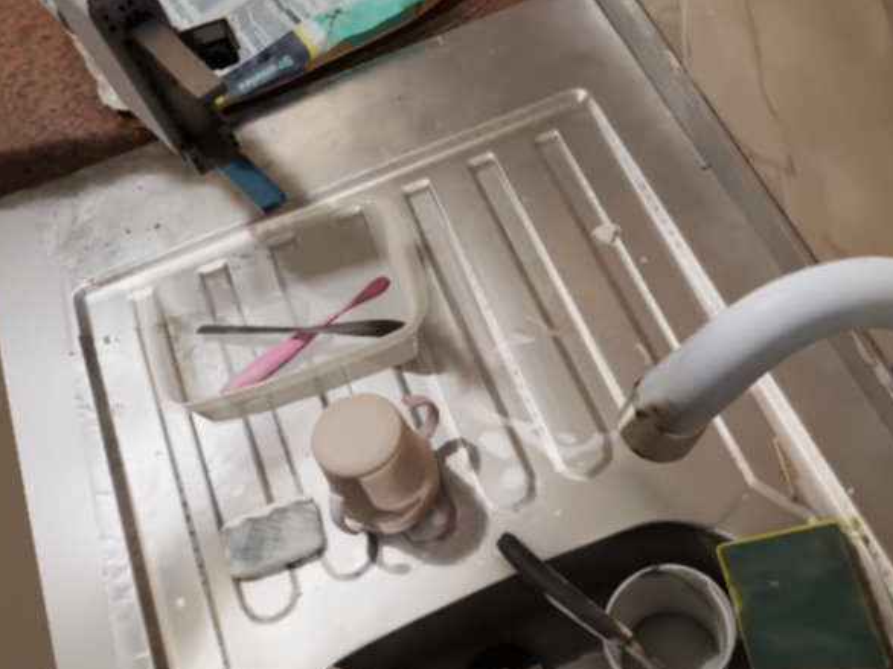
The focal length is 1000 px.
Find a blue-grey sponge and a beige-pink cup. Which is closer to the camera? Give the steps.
Blue-grey sponge: pixel (262, 537), depth ≈ 75.4 cm
Beige-pink cup: pixel (378, 445), depth ≈ 68.3 cm
Compare the depths: 68.3 < 75.4
Closer: beige-pink cup
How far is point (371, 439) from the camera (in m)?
0.686
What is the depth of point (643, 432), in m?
0.292
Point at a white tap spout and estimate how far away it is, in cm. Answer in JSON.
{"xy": [782, 304], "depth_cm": 25.4}
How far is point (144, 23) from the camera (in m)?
0.640
